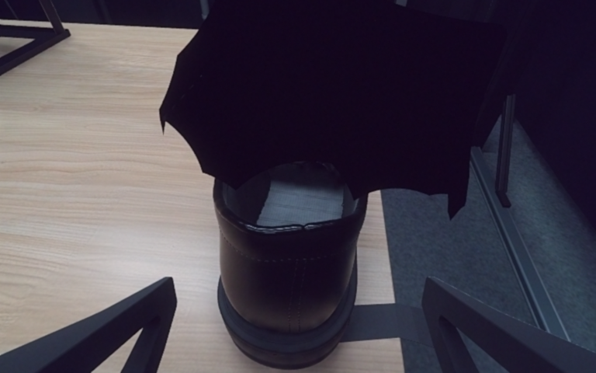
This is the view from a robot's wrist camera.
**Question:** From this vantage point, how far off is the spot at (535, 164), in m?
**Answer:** Estimated at 1.377 metres.

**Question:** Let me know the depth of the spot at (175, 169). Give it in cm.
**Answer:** Depth: 28.8 centimetres.

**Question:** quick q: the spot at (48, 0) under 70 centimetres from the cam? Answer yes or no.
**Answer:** Yes.

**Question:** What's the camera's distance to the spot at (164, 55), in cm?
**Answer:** Somewhere near 46.7 centimetres.

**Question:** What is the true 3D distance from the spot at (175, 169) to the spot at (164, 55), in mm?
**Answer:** About 268 millimetres apart.

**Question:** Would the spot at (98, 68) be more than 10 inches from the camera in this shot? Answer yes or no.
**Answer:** Yes.

